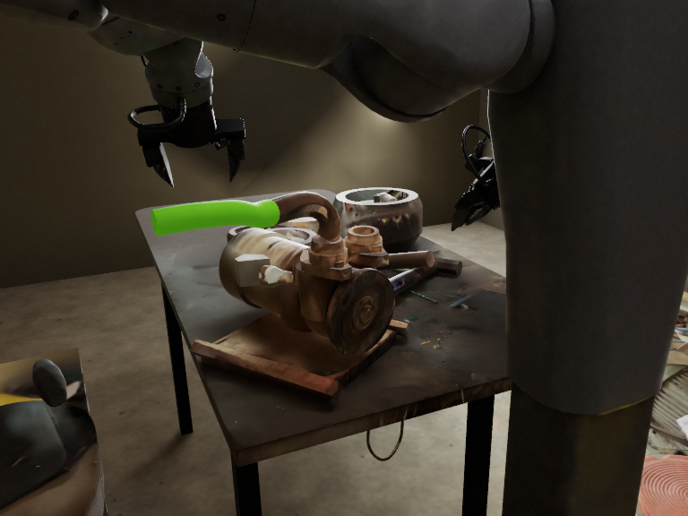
larger camera distance the point at (23,15) or the rusty motor pump @ (304,334): The rusty motor pump @ (304,334)
the point at (561,147) z distance from camera: 49 centimetres
the point at (441,79) distance from viewpoint: 42 centimetres
depth reading for the point at (530,151): 51 centimetres
the point at (343,370) depth (from camera): 86 centimetres
